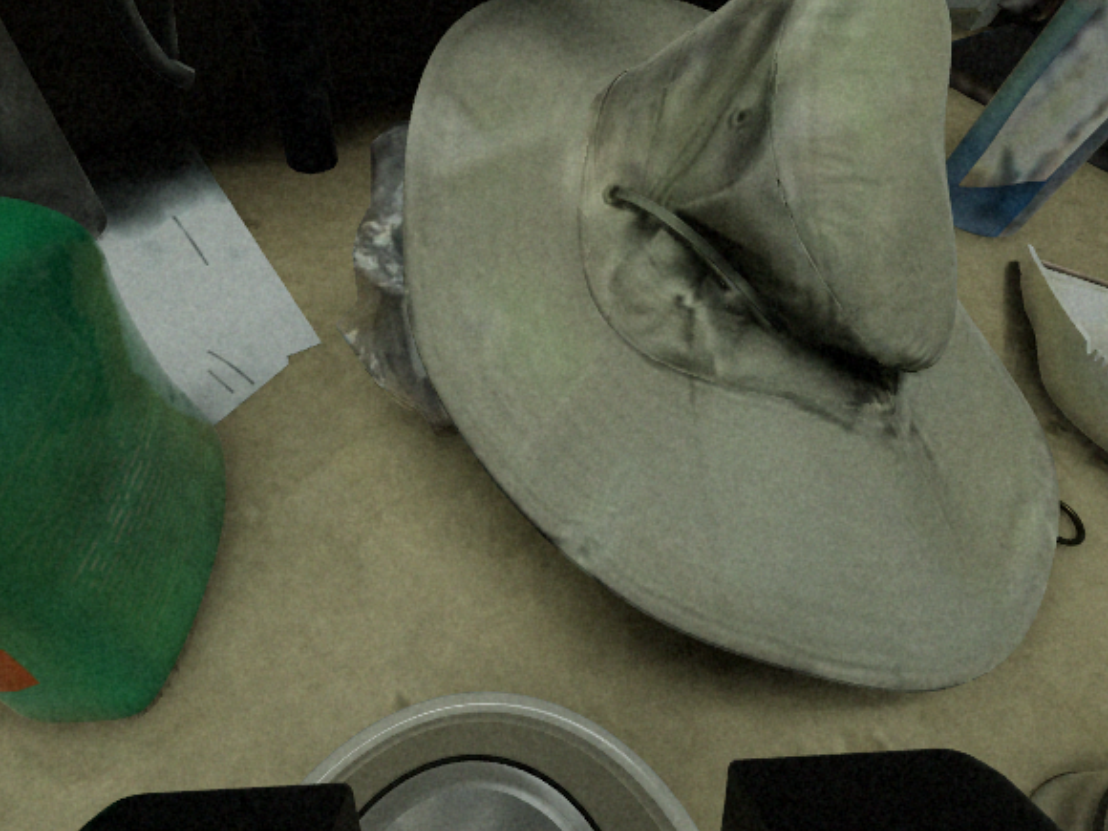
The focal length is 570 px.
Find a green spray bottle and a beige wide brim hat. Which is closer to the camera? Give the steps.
Green spray bottle: pixel (18, 400), depth ≈ 12.5 cm
Beige wide brim hat: pixel (621, 253), depth ≈ 24.1 cm
Comparison: 12.5 < 24.1
Closer to the camera: green spray bottle
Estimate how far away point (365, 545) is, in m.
0.23
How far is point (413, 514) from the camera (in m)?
0.24
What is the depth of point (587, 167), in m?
0.26
